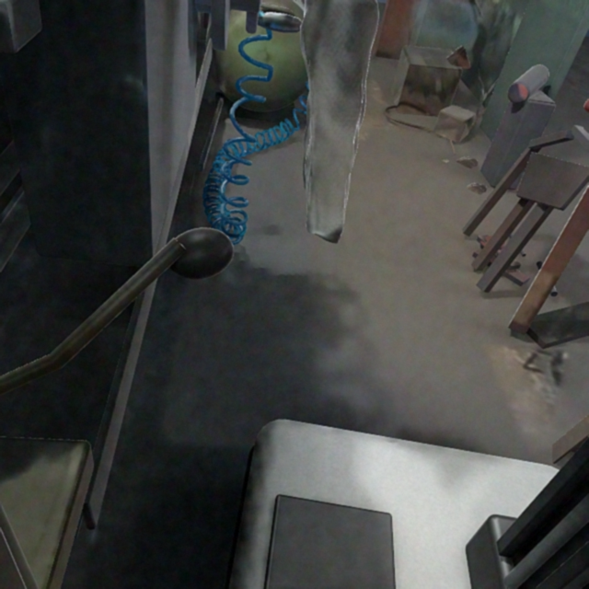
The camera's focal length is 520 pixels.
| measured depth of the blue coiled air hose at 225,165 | 1087mm |
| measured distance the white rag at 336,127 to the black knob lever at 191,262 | 343mm |
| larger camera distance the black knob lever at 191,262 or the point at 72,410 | the point at 72,410 |
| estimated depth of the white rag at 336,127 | 586mm |
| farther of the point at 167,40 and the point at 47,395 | the point at 47,395 |
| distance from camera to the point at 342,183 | 624mm |
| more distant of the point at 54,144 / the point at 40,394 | the point at 40,394 |
